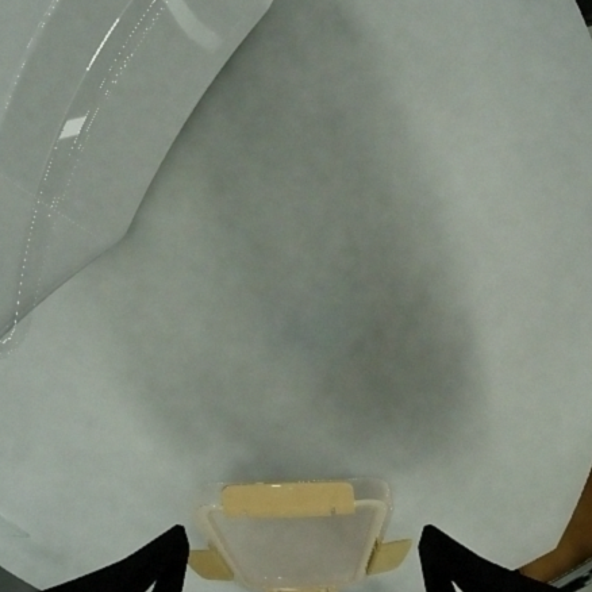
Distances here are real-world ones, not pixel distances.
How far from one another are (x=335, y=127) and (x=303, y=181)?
19 mm

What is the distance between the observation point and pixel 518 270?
0.350 ft

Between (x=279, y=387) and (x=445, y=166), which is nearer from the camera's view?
(x=445, y=166)

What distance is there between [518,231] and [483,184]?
24 mm

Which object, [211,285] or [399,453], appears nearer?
[211,285]

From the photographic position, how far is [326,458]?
147mm

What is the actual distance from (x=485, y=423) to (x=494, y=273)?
84 mm

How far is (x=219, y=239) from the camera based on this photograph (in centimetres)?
10.1

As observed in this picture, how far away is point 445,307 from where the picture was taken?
0.370 feet

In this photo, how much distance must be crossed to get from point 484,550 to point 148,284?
385 millimetres

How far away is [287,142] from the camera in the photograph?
0.293 feet

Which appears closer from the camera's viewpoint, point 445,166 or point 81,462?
point 445,166

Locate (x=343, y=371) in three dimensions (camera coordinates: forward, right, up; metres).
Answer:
(0.124, 0.018, -0.028)

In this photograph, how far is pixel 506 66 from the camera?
76 mm

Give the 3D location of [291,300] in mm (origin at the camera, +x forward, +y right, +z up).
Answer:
(111, -2, -2)

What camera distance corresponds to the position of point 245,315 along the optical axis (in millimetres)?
113

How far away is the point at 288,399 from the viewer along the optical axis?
0.424 feet
